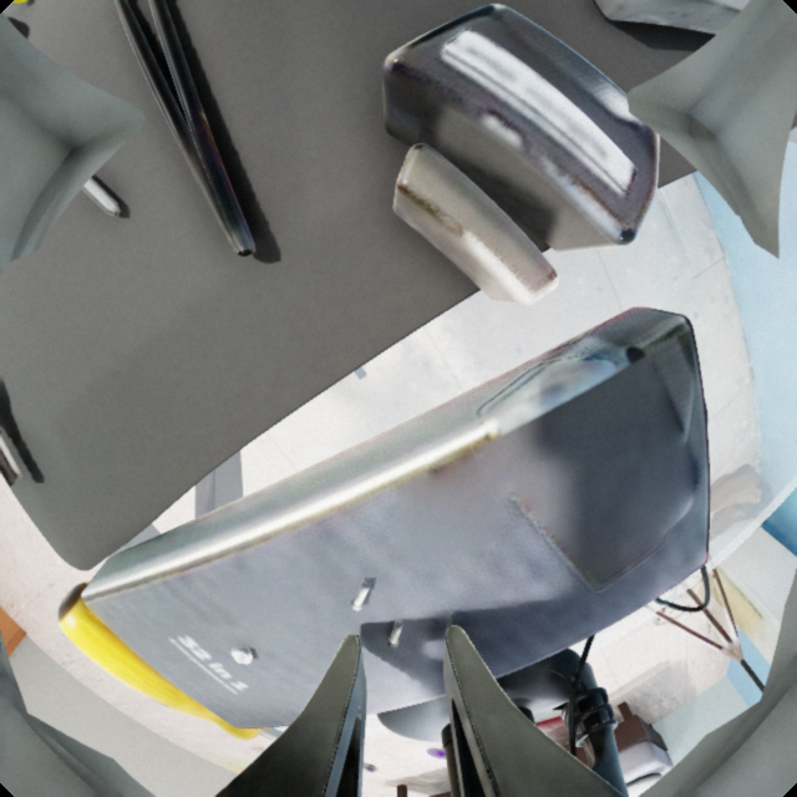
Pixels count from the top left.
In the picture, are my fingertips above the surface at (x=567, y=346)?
No.
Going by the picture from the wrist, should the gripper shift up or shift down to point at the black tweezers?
Up.
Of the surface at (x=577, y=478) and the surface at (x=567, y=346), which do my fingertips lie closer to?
The surface at (x=577, y=478).
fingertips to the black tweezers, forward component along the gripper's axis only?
0.020 meters.
